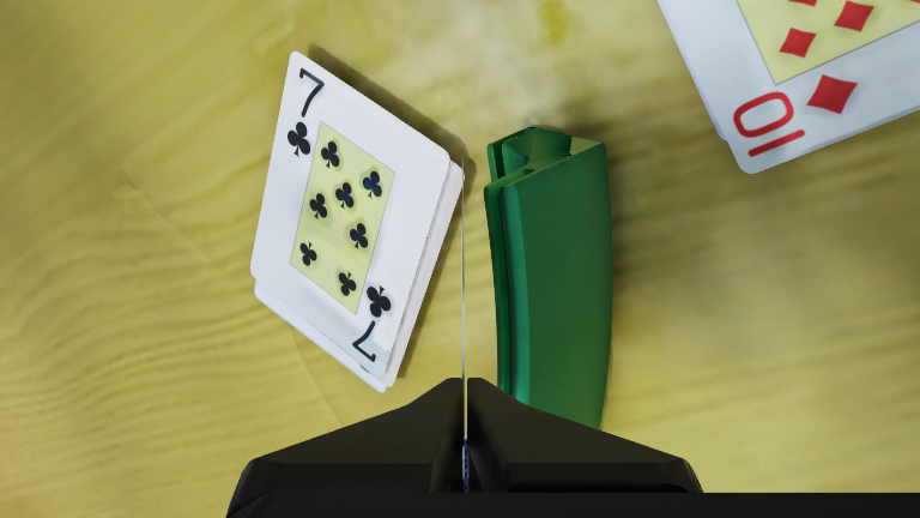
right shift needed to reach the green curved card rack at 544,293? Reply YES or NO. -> YES
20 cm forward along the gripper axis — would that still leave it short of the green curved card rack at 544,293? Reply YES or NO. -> NO
